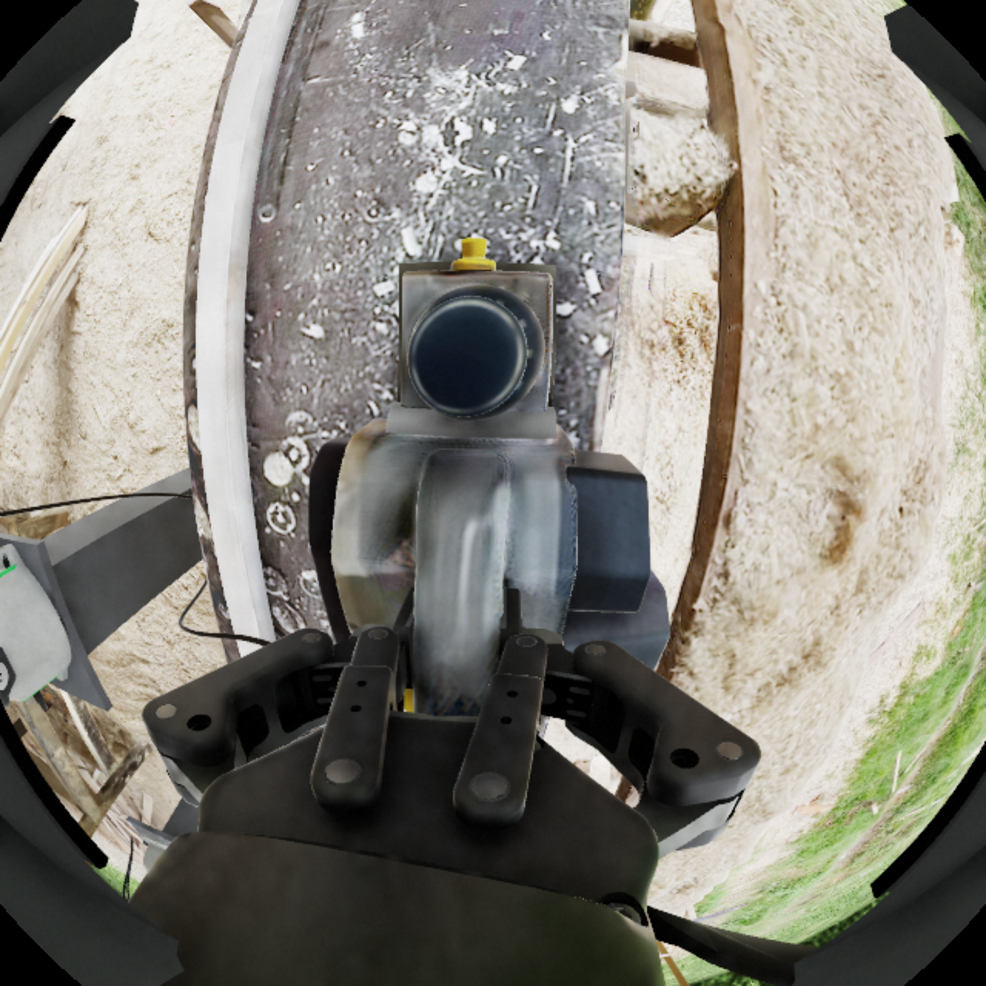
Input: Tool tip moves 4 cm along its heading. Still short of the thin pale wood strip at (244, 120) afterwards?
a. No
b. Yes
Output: b. Yes
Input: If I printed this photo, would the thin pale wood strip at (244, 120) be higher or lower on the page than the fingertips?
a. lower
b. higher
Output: b. higher
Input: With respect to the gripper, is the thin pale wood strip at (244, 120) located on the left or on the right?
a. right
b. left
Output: b. left
